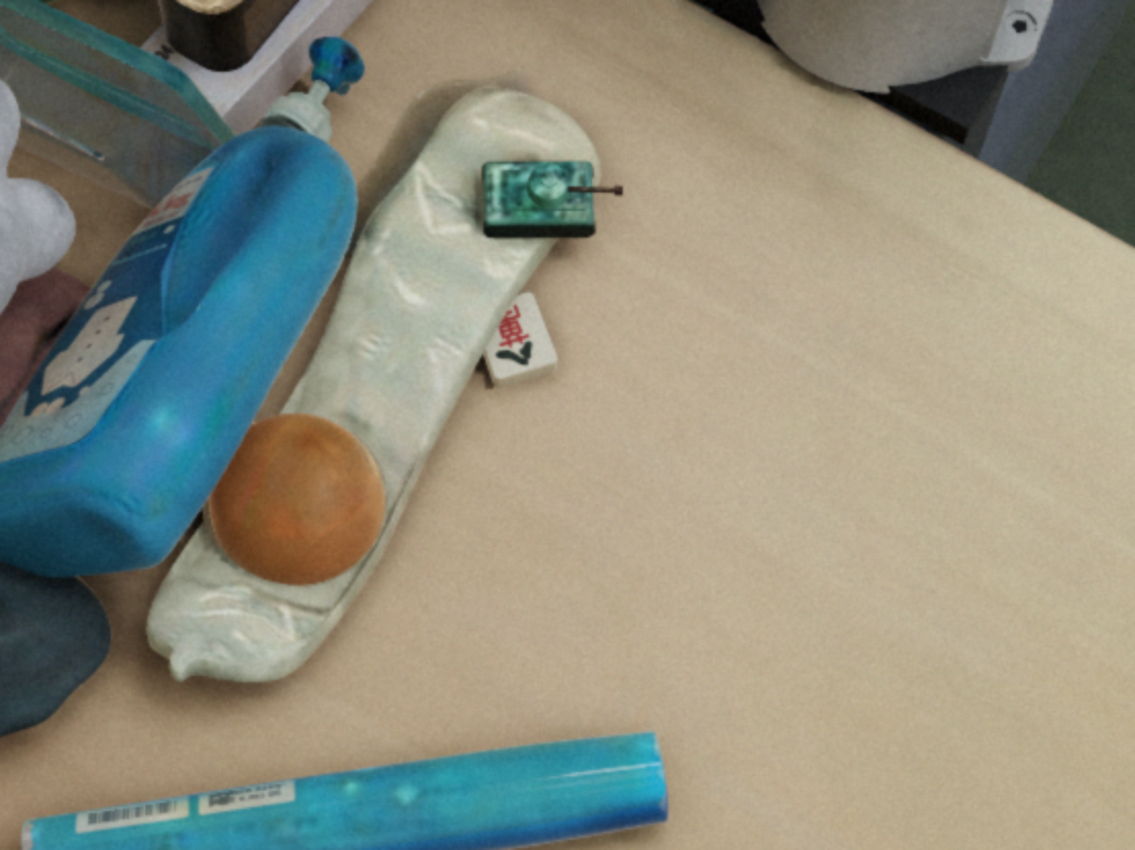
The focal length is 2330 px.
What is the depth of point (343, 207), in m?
1.103
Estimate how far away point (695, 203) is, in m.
1.218
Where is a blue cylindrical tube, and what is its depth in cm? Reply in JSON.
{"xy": [298, 840], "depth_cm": 104.6}
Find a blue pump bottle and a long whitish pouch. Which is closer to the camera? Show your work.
Blue pump bottle: pixel (201, 349), depth ≈ 105.3 cm
Long whitish pouch: pixel (418, 238), depth ≈ 117.3 cm
Comparison: 105.3 < 117.3
Answer: blue pump bottle
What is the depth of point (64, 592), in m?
1.101
